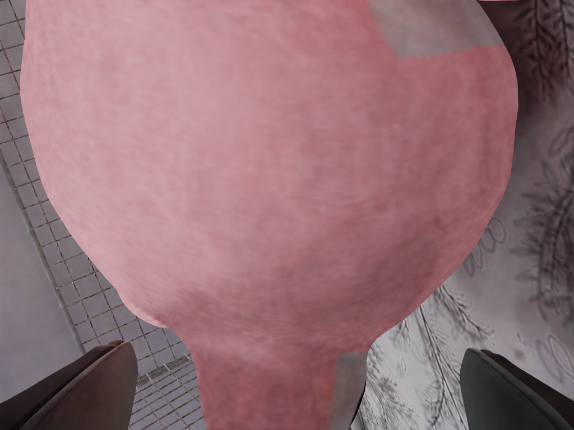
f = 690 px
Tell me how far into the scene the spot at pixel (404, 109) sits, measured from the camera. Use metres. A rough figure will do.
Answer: Estimated at 0.10 m.
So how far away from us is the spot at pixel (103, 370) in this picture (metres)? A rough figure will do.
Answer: Estimated at 0.13 m.
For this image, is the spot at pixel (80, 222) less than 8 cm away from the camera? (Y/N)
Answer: N.
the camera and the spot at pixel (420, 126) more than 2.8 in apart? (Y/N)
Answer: Y.
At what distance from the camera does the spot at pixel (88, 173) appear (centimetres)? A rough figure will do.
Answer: Roughly 12 cm.
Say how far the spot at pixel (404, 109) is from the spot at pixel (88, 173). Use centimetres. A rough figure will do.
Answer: They're about 6 cm apart.
